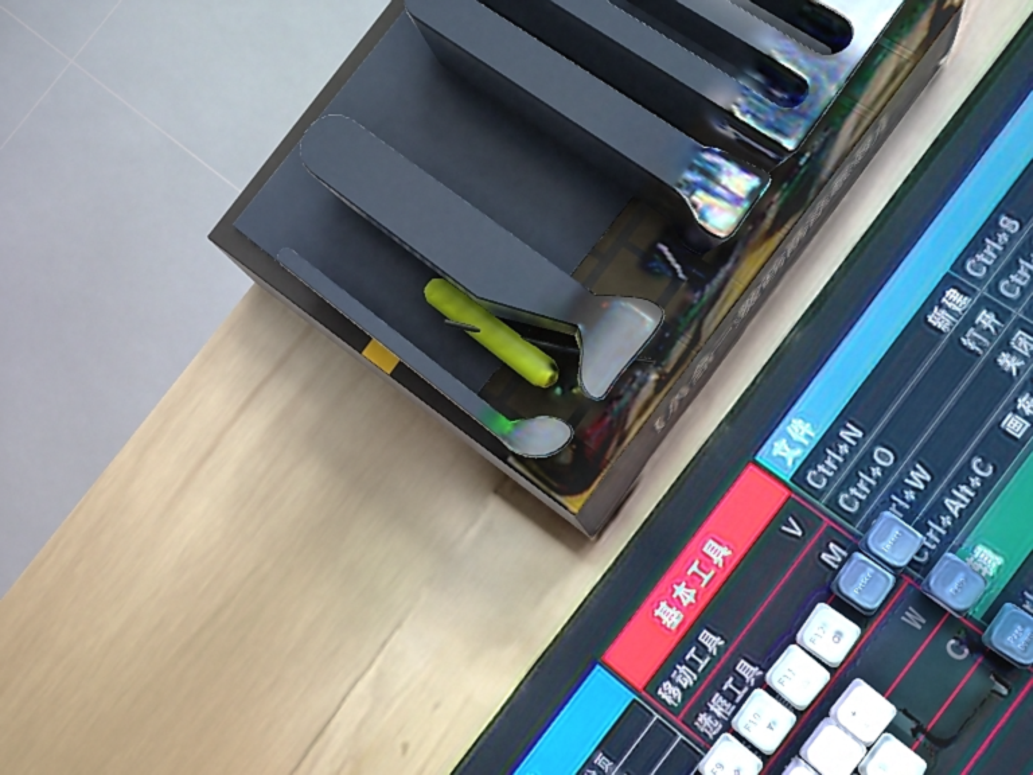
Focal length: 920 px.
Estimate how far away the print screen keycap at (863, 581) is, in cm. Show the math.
Actual size ≈ 1.7 cm
Opposite edges: (848, 603), (876, 563)
Apparent size = √((876 - 848)² + (603 - 563)²) = 49 px
Depth = focal length × actual size / apparent size = 920 × 1.7 / 49 = 31.9 cm
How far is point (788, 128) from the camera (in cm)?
29.2
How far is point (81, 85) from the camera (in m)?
1.359
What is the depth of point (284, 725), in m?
0.370
